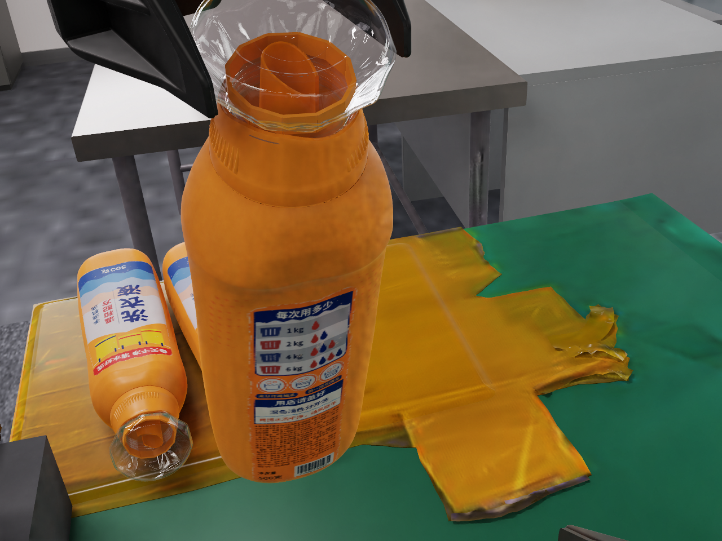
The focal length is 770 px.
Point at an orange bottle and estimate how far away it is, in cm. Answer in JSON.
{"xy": [269, 233], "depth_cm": 26.4}
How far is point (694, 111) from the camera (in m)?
1.651
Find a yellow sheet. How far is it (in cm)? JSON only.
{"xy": [488, 430], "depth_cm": 67.1}
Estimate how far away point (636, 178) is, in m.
1.711
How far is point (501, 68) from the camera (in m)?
1.444
